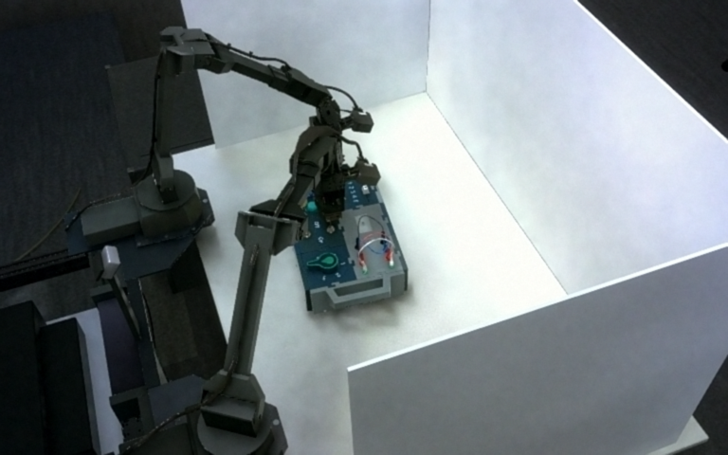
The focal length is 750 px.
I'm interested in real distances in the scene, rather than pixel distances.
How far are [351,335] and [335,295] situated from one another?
3.94 inches

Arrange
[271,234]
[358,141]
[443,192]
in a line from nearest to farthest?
[271,234], [443,192], [358,141]

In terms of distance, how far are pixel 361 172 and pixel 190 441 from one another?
0.627 metres

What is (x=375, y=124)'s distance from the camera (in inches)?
79.25

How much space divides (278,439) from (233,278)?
0.478 meters

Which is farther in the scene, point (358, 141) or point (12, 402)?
point (358, 141)

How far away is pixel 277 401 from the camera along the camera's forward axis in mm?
1478

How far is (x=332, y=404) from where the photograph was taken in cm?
147.0

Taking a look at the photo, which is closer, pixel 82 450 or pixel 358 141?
pixel 82 450

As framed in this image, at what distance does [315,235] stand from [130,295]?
1.328 feet

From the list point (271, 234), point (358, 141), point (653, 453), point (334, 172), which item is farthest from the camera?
point (358, 141)

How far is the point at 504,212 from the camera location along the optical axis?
5.872 feet

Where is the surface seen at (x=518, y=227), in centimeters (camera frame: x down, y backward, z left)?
(-0.1, -175.9, -36.3)

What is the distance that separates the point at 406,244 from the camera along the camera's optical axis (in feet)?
5.691

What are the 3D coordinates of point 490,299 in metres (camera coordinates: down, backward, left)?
(0.155, -1.625, -0.274)

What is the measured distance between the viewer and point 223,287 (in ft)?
5.468

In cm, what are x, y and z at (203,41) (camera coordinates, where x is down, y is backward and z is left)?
(-34.8, -140.2, 30.0)

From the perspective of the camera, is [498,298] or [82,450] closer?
[82,450]

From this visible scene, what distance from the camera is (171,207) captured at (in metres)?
1.583

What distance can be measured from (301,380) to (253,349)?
31.9cm

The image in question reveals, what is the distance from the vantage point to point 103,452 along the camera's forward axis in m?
1.485

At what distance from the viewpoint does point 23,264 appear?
1585 millimetres

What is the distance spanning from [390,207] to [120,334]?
0.684m
